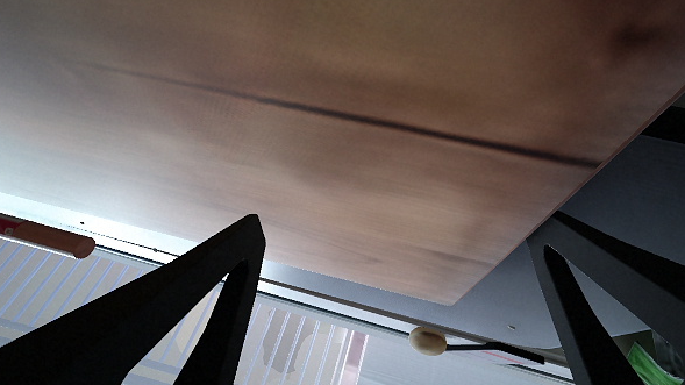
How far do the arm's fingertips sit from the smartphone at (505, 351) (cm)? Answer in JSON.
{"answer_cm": 39.9}
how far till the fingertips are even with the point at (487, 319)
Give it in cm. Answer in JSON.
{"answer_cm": 11.3}
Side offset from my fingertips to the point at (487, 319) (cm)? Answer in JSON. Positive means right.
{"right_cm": 9.7}
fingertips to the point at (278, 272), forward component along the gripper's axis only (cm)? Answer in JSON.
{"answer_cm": 17.6}
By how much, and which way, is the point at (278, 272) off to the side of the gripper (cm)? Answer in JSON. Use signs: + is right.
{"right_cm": -12.5}
